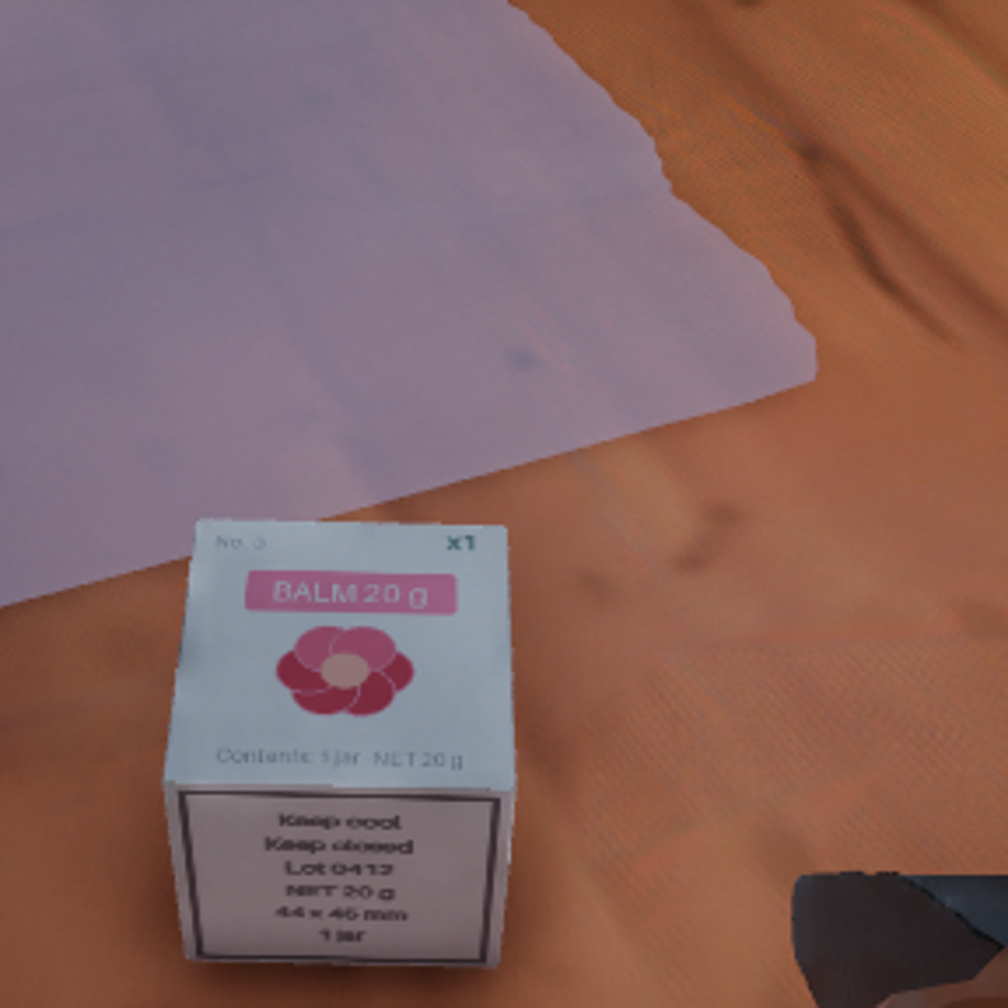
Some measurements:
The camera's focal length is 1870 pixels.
The depth of the small white box is 0.23 m.
To fit around the small white box, the fingers should spread 0.04 m.
